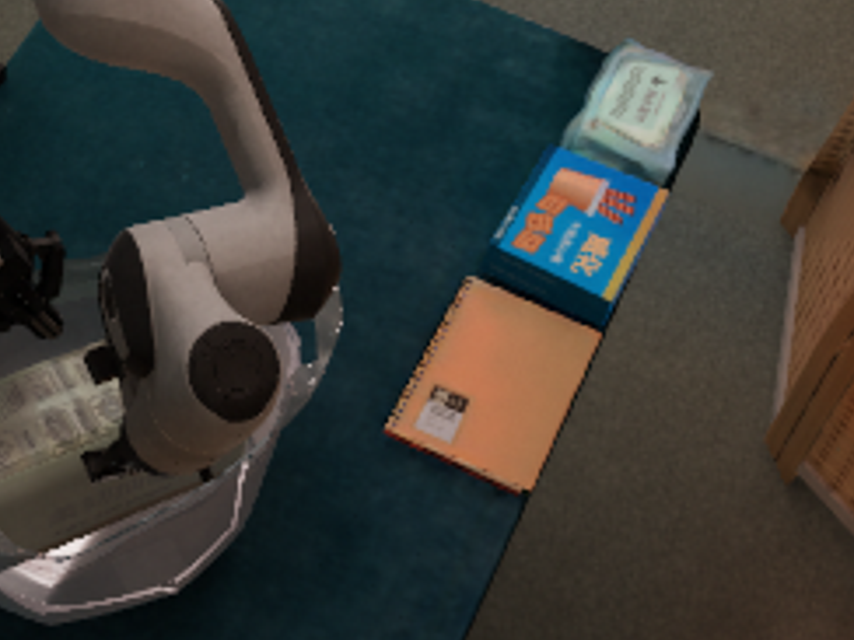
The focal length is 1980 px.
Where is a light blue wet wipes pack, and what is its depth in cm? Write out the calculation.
Pixel: (624, 110)
Edges: (588, 89), (685, 130)
Apparent size = √((685 − 588)² + (130 − 89)²) = 105 px
True size ≈ 11.4 cm
Depth = focal length × true size ÷ apparent size = 1980 × 11.4 ÷ 105 = 215.0 cm
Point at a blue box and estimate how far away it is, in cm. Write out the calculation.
Pixel: (579, 267)
Edges: (514, 203), (636, 259)
Apparent size = √((636 − 514)² + (259 − 203)²) = 134 px
True size ≈ 13.9 cm
Depth = focal length × true size ÷ apparent size = 1980 × 13.9 ÷ 134 = 205.4 cm
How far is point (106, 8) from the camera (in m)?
1.44
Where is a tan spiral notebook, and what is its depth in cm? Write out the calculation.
Pixel: (474, 393)
Edges: (427, 352), (563, 417)
Apparent size = √((563 − 427)² + (417 − 352)²) = 151 px
True size ≈ 14.9 cm
Depth = focal length × true size ÷ apparent size = 1980 × 14.9 ÷ 151 = 195.4 cm
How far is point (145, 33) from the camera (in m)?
1.46
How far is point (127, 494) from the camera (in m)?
1.82
